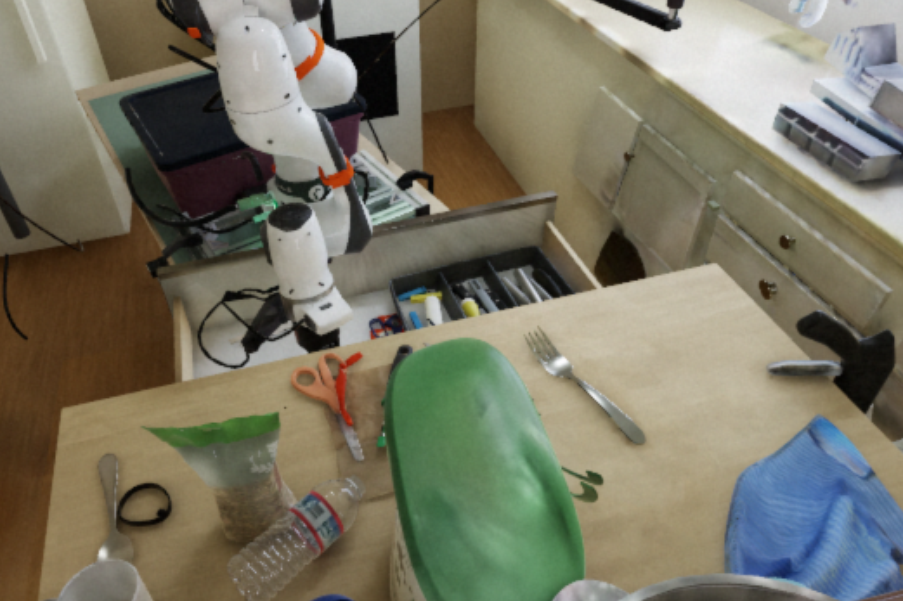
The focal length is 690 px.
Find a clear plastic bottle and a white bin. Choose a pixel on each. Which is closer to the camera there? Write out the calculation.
Clear plastic bottle: pixel (278, 544), depth ≈ 74.8 cm
White bin: pixel (451, 480), depth ≈ 60.7 cm
Compare the depths: 60.7 < 74.8
Answer: white bin
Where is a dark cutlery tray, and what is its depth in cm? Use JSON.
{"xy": [491, 279], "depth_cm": 141.4}
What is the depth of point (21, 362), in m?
2.291
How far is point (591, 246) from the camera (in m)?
2.437
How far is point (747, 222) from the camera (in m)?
1.588
